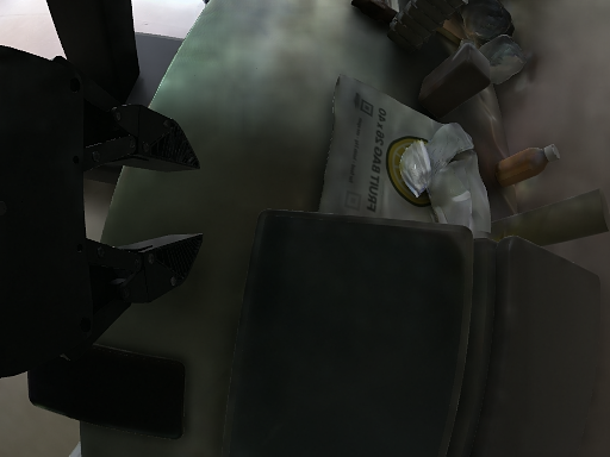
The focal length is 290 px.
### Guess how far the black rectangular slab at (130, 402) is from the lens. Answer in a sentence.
From the lens, the black rectangular slab at (130, 402) is about 19.1 cm away.

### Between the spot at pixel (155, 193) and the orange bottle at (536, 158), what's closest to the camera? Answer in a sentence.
Depth-wise, of the spot at pixel (155, 193) and the orange bottle at (536, 158), the nearer is the spot at pixel (155, 193).

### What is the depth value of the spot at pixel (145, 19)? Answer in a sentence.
From the lens, the spot at pixel (145, 19) is about 109.3 cm away.

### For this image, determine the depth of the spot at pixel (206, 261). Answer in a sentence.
The distance from the camera to the spot at pixel (206, 261) is 25.5 cm.

